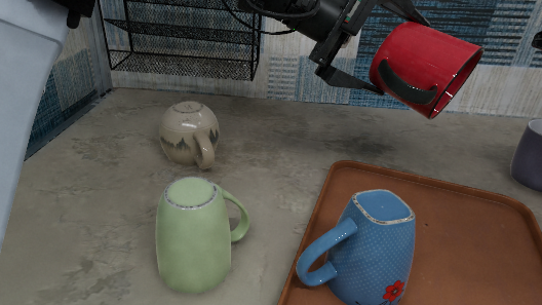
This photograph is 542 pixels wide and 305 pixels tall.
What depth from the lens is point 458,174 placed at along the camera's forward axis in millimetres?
615

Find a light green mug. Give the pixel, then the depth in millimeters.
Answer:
(201, 234), 336 millimeters

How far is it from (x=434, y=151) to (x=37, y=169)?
69.6 cm

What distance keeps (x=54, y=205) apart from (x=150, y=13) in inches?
20.86

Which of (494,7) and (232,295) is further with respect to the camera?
(494,7)

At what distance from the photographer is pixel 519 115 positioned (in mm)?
864

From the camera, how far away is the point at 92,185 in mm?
510

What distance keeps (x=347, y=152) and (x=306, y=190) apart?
0.486 feet

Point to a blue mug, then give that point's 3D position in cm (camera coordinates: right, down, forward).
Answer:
[353, 265], at (7.7, 10.9, 35.2)

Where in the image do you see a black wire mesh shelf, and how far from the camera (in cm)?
(129, 29), 75.3 cm

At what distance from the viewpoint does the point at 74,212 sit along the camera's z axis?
457 mm

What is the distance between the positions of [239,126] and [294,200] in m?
0.25

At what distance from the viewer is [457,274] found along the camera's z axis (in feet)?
1.40

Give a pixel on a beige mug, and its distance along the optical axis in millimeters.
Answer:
[195,143], 543 millimeters

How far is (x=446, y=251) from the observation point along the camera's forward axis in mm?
456

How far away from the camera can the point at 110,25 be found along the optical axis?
2.673 ft

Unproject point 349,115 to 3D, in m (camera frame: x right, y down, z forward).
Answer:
(0.169, -0.083, 0.791)

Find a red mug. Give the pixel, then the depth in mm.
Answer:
(433, 61), 379 mm

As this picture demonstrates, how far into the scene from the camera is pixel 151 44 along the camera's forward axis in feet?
2.74

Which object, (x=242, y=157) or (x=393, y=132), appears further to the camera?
(x=393, y=132)

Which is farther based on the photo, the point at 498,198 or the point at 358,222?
the point at 498,198

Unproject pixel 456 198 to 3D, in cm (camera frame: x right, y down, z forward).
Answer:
(26.7, 6.7, 55.0)
